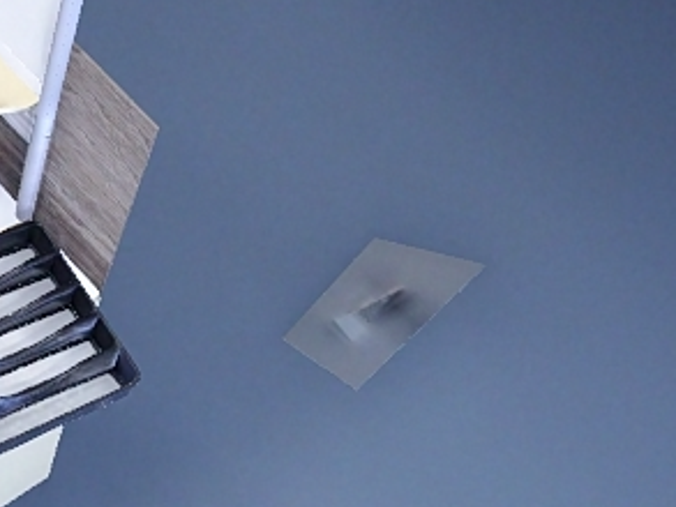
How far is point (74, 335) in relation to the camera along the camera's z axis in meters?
2.422

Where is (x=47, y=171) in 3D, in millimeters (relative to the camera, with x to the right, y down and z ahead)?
(-406, -115, 2447)

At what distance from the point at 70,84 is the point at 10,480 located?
2.565ft

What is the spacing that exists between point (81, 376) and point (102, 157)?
0.305m

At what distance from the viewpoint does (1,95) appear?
7.731ft

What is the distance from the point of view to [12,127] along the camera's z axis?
2460 millimetres

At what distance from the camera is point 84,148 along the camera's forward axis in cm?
235.0

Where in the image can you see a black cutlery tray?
(12, 300)

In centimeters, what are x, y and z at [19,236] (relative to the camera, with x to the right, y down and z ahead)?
(-45.3, -2.5, 249.0)

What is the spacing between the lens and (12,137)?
8.109 ft

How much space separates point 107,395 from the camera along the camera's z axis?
92.26 inches

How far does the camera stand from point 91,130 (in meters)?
2.317

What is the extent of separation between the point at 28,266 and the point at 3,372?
0.547 ft

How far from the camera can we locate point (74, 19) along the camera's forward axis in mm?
2214

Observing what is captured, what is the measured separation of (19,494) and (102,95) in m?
0.884
